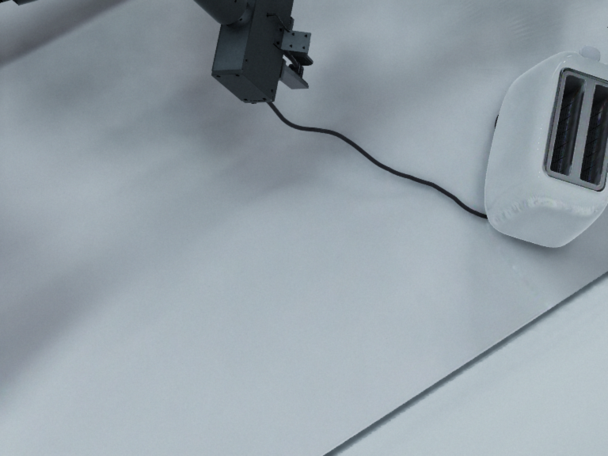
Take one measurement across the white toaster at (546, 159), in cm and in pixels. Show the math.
Actual size ≈ 25.1 cm
Edges: (546, 58), (546, 246)
Size in pixels = 246 − 58 = 188 px
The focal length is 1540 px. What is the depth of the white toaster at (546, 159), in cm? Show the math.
Distance from the camera = focal length × actual size ÷ size in pixels = 1540 × 25.1 ÷ 188 = 205.6 cm
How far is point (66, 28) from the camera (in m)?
2.02
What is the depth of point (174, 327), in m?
1.96
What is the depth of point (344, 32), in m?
2.13
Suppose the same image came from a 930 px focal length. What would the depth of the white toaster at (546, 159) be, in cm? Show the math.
Distance from the camera = focal length × actual size ÷ size in pixels = 930 × 25.1 ÷ 188 = 124.2 cm
